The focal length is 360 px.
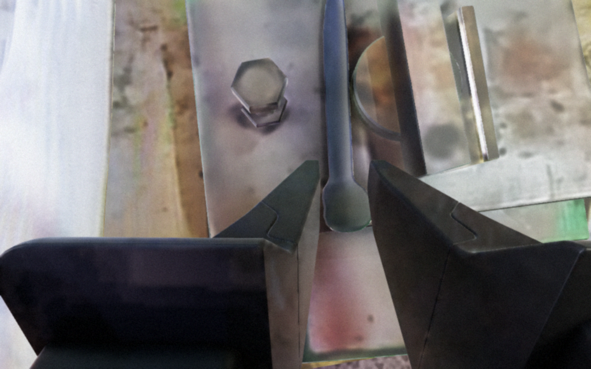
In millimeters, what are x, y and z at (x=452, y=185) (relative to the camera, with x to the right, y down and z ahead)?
(58, 1, 133)

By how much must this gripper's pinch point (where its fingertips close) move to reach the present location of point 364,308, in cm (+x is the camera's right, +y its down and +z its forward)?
(1.2, 5.0, 3.0)

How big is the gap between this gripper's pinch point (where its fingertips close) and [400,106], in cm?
3.5

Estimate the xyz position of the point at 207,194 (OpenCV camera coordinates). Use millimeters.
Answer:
(-32, 4, 132)

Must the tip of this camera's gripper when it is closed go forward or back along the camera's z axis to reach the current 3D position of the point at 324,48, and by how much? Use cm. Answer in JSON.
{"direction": "forward", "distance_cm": 2.5}

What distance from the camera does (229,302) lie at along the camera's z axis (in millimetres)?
38

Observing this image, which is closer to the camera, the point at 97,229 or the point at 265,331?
the point at 265,331

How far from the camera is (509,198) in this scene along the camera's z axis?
0.436 feet

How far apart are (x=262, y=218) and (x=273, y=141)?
0.071 meters

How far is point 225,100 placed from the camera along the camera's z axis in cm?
13.6

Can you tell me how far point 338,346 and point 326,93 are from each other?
9.5 cm

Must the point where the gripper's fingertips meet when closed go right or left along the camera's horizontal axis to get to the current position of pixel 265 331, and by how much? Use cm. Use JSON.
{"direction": "left", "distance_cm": 1.8}

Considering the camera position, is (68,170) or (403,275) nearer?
(403,275)

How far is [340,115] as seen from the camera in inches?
5.14

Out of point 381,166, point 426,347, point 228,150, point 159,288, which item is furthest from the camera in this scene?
point 228,150

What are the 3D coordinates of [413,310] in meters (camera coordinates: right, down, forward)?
(0.024, 0.026, 0.075)

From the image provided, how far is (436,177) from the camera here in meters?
0.133

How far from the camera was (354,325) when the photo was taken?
5.47 inches

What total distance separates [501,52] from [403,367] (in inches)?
27.17

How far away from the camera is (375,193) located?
0.097 metres

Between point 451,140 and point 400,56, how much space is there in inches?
1.24

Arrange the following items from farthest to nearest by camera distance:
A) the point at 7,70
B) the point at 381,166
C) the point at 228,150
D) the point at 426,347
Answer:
the point at 7,70
the point at 228,150
the point at 381,166
the point at 426,347

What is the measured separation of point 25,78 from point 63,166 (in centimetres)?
4.5

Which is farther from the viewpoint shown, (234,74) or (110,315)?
(234,74)

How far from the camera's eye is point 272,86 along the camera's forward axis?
11.3cm

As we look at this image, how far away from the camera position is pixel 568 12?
0.141 meters

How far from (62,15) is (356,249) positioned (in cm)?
15.6
